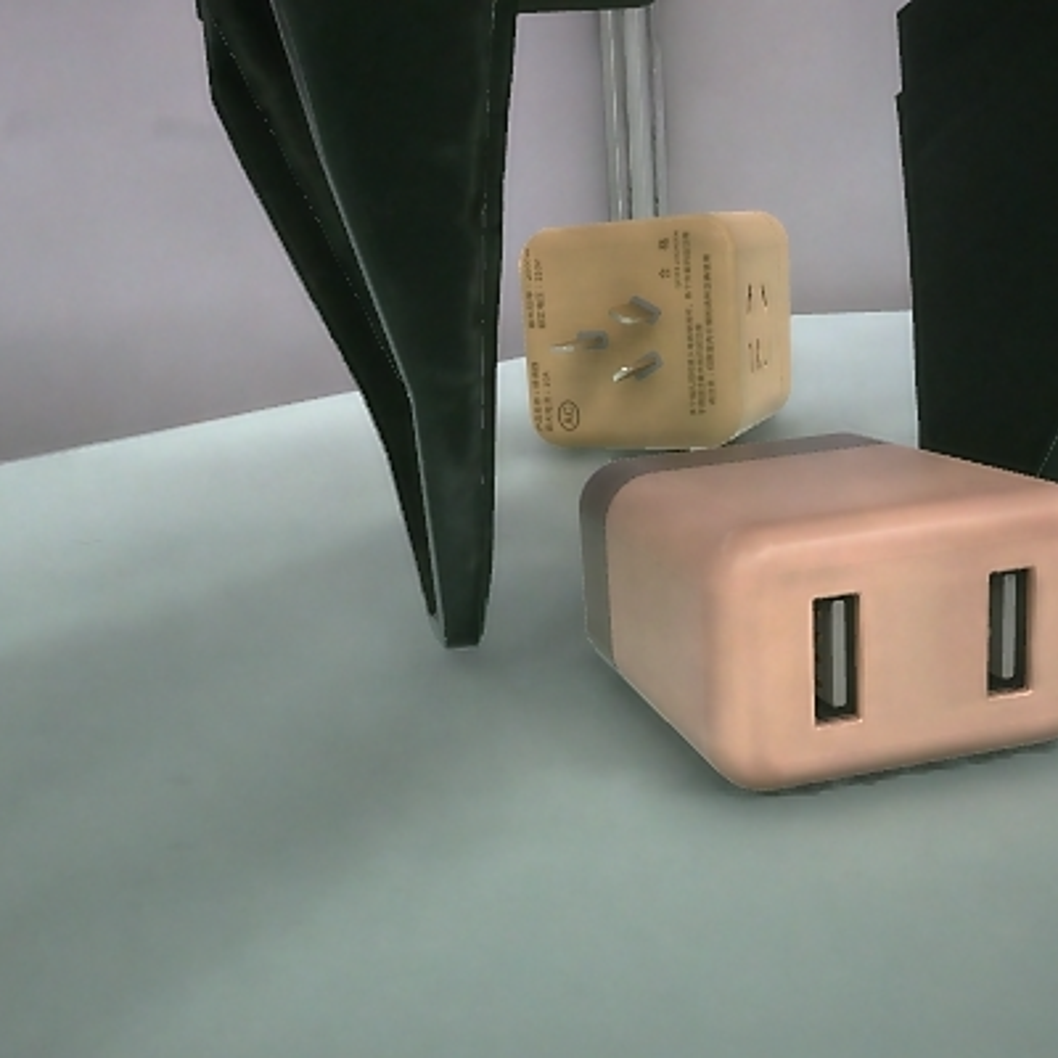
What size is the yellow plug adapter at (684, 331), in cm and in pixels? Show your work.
Actual size ≈ 7.4 cm
Edges: (524, 343), (790, 324)
Size in the image = √((790 - 524)² + (343 - 324)²) = 267 px
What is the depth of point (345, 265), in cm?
12.8
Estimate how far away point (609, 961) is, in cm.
9.0
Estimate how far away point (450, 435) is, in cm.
12.1
